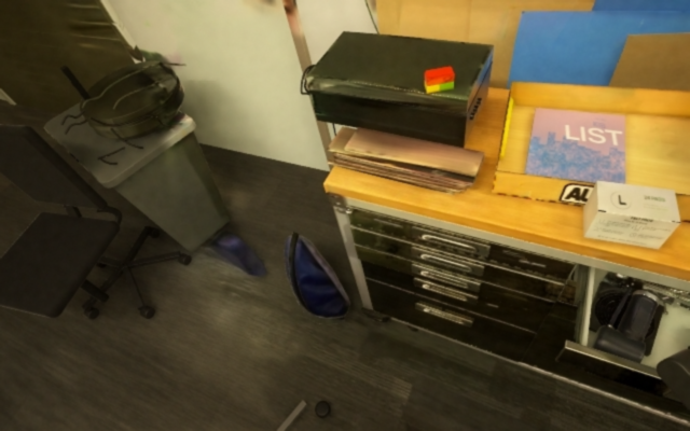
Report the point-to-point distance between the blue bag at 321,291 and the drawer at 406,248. 0.69 metres.
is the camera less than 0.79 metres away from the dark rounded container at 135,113 No.
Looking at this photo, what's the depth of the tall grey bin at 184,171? 1.92 metres.
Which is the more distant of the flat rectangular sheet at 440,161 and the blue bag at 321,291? The blue bag.
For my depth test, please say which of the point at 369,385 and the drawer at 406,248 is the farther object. The point at 369,385.
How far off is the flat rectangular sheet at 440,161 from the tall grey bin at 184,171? 1.40 metres.
